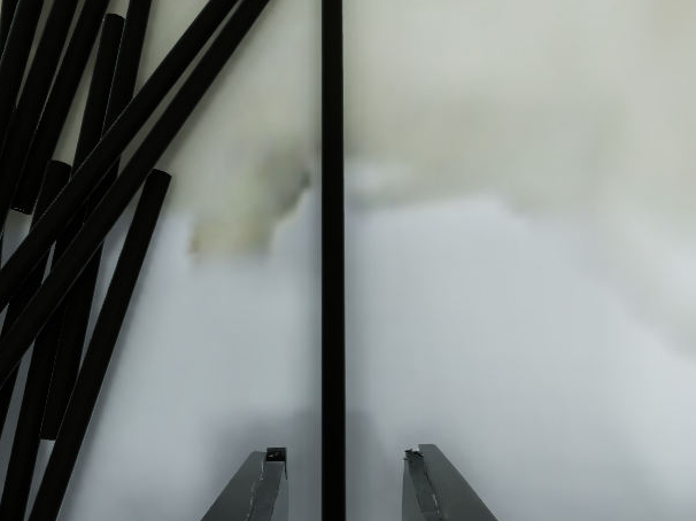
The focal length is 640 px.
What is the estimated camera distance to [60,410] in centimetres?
10.7

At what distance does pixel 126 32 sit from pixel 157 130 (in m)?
0.023

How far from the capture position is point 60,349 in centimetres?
10.9

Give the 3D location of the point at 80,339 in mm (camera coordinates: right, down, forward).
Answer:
(-46, 14, 110)

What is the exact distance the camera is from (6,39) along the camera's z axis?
12.2cm

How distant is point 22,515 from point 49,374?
2.3cm

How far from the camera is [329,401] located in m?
0.107

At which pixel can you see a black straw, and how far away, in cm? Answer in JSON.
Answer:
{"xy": [52, 223], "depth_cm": 10.9}

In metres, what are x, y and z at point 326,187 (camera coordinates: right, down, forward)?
(-0.004, -0.013, 0.115)

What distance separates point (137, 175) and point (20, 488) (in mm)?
56

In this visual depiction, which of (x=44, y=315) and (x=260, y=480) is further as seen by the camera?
(x=44, y=315)

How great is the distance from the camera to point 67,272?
0.107 meters

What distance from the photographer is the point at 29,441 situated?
10.6 cm

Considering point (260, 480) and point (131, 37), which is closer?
point (260, 480)

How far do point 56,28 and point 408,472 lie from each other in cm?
10.2

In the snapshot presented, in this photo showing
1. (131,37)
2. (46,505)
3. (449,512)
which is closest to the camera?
(449,512)

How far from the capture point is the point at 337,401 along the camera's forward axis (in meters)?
0.107

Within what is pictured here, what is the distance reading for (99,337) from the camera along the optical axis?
0.354 ft
